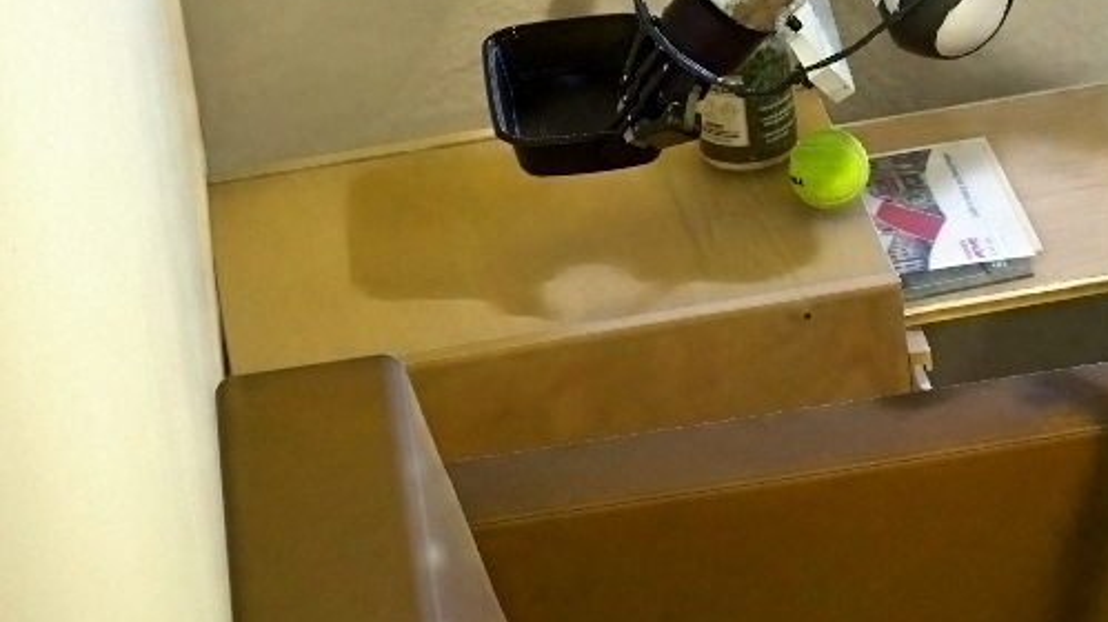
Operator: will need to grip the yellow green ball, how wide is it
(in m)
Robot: Approximately 0.07 m.
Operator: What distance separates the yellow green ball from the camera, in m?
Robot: Approximately 4.02 m.
